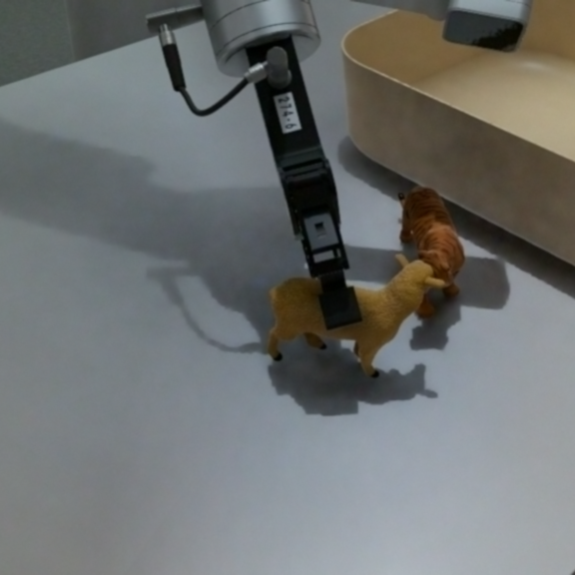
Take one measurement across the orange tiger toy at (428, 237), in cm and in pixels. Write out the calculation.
Physical size ~ 6.7 cm
Edges: (409, 191), (454, 296)
Apparent size = sqrt((454 - 409)**2 + (296 - 191)**2) = 114 px
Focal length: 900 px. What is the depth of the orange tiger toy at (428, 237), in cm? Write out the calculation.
Distance from the camera = focal length * physical size / apparent size = 900 * 6.7 / 114 = 52.9 cm
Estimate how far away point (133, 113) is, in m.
0.721
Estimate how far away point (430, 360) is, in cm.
49.3
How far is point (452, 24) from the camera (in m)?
0.472
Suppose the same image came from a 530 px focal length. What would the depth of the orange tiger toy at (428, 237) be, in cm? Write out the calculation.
Distance from the camera = focal length * physical size / apparent size = 530 * 6.7 / 114 = 31.1 cm
